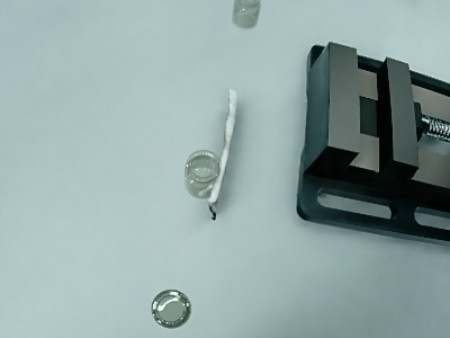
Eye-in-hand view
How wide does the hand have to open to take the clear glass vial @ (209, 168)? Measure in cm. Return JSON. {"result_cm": 1.8}
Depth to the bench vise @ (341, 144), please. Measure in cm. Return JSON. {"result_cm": 19.1}
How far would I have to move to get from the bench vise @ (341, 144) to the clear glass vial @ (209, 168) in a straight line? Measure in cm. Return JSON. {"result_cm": 8.2}
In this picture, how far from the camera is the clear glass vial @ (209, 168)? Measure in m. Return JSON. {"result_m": 0.231}
